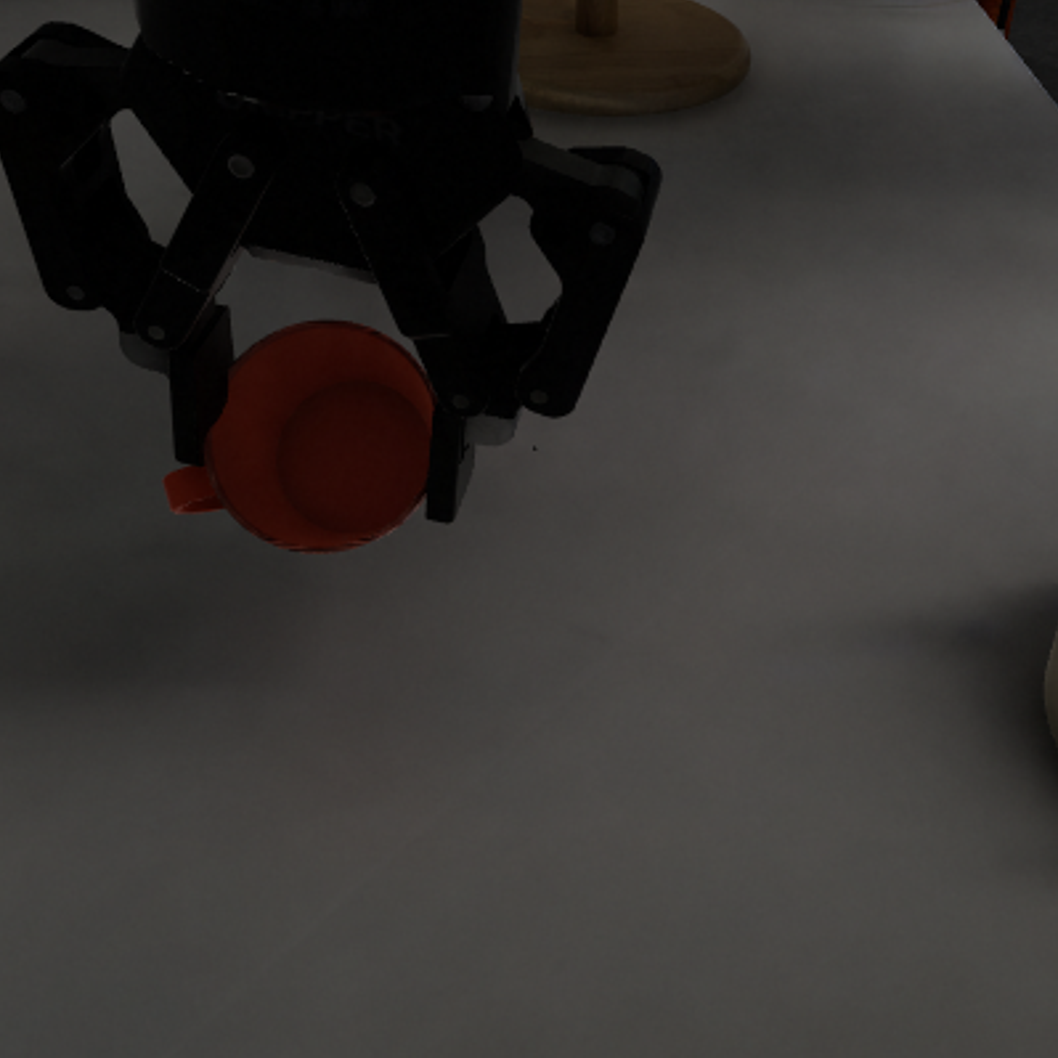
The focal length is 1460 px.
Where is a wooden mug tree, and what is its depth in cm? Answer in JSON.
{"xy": [571, 67], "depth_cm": 73.7}
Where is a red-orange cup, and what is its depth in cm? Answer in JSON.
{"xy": [322, 393], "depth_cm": 40.3}
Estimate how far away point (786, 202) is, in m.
0.664
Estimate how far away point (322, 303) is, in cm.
56.2
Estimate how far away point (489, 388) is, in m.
0.334
